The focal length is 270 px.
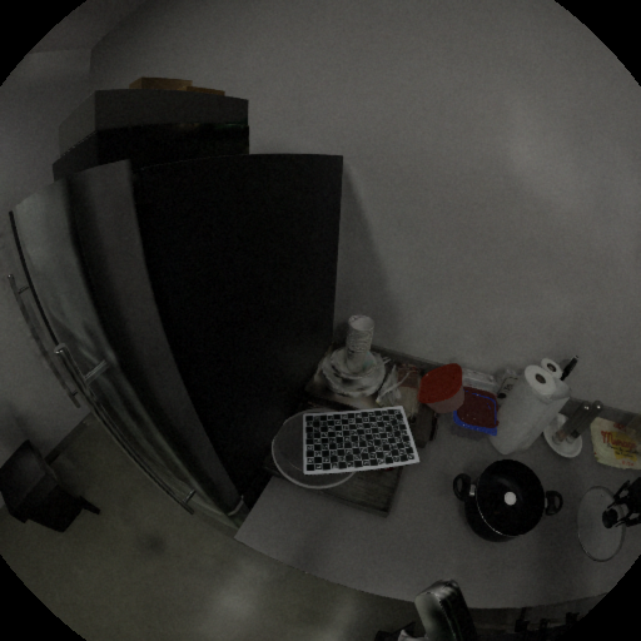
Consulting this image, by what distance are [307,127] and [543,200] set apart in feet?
2.419

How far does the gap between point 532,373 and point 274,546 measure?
0.871 m

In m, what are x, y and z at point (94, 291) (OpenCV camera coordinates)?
(-0.227, -0.030, 0.208)

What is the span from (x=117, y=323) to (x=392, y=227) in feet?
2.469

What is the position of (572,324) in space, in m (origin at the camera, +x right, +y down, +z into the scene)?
(0.860, 0.015, 0.651)

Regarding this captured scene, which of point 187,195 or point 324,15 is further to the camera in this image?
point 324,15

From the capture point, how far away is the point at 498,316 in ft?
2.526

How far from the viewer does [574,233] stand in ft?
1.733

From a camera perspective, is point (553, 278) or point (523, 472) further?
point (553, 278)

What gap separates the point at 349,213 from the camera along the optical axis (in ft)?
2.653

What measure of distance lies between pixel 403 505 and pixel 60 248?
884 millimetres

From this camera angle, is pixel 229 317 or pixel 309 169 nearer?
pixel 229 317

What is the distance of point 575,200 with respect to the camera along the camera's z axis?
48.2 cm

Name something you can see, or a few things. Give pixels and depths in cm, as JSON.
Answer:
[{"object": "round shallow dish", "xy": [286, 453], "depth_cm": 66.1}, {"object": "paper towel roll", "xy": [532, 391], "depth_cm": 60.5}, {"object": "checkerboard", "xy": [379, 448], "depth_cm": 65.8}, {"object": "black cooking pot", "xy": [498, 526], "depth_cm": 50.6}, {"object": "fridge", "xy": [95, 230], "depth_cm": 18.5}]

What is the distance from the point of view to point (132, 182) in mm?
201

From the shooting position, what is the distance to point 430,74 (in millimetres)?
484

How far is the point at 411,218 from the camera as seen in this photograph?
741 millimetres

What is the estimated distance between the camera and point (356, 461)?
63.1 cm
